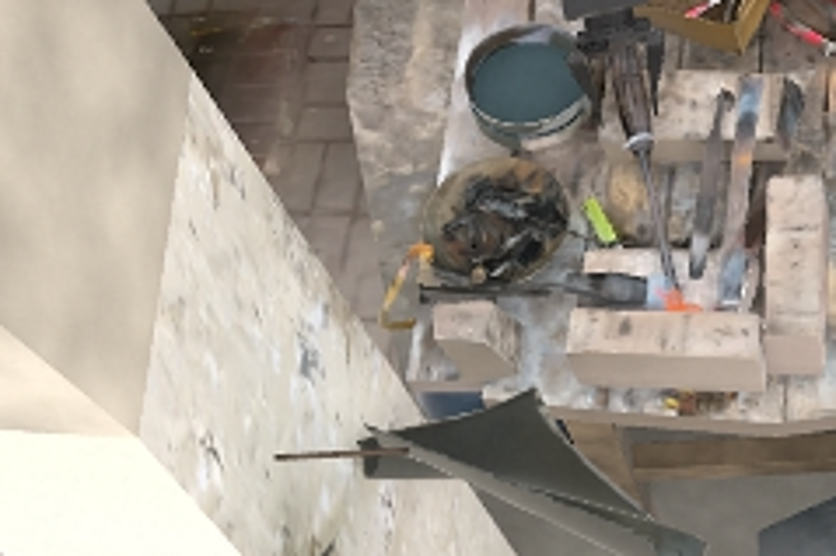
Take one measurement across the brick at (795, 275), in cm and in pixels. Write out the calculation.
Physical span ~ 21.7 cm
Edges: (795, 174), (795, 374)
Span in the image = 374 - 174 = 200 px
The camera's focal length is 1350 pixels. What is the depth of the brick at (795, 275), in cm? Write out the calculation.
Depth = focal length * physical span / span in the image = 1350 * 21.7 / 200 = 146.5 cm
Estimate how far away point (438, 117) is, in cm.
271.8
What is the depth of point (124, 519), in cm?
108.3
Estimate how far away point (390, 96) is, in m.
2.773
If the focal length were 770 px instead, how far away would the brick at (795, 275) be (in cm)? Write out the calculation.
Depth = focal length * physical span / span in the image = 770 * 21.7 / 200 = 83.5 cm
